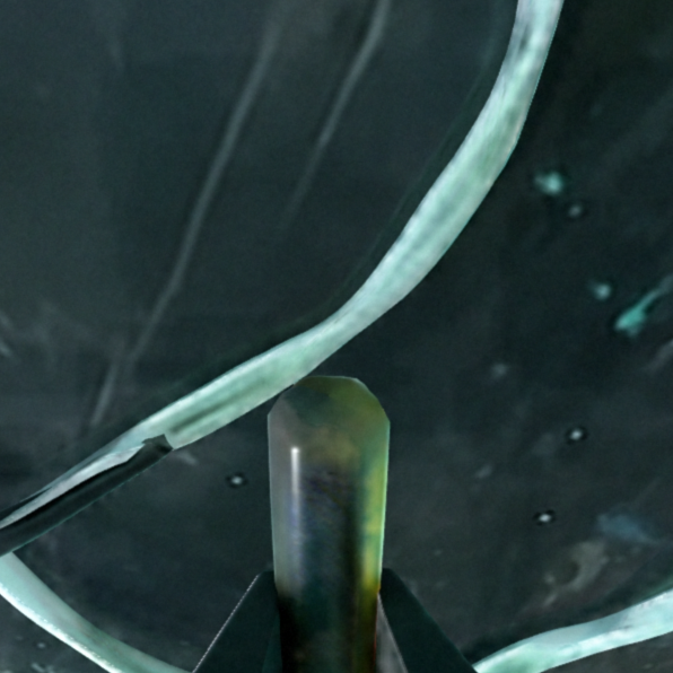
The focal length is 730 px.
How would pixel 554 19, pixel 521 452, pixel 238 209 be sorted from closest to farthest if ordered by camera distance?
pixel 554 19
pixel 238 209
pixel 521 452

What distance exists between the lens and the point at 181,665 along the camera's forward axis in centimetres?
19.7

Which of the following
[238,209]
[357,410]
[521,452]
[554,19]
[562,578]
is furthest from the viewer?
[562,578]

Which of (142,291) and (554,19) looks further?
(142,291)

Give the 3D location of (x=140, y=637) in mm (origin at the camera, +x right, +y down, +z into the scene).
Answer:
(-52, 80, 190)

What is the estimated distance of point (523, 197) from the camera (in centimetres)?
12.9

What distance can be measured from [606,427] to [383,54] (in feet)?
0.30

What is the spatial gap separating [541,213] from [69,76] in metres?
0.08

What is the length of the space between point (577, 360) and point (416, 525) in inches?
2.15

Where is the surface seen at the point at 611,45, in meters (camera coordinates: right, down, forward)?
(0.043, -0.046, 0.117)

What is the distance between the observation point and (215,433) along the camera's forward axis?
6.11 inches

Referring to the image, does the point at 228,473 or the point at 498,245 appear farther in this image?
the point at 228,473

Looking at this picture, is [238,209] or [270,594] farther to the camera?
[238,209]

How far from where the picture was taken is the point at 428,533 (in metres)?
0.17

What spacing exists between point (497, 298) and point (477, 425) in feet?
0.10

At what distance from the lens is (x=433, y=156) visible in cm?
12.5

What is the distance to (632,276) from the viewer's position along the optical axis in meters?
0.14

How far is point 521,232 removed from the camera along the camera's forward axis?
13.3cm

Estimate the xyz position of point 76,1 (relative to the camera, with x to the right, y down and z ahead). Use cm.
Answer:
(-4.0, -5.1, 11.1)

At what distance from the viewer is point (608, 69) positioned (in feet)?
0.39

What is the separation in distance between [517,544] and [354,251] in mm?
87

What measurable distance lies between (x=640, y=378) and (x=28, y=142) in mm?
124

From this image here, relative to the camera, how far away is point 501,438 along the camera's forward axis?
0.16m
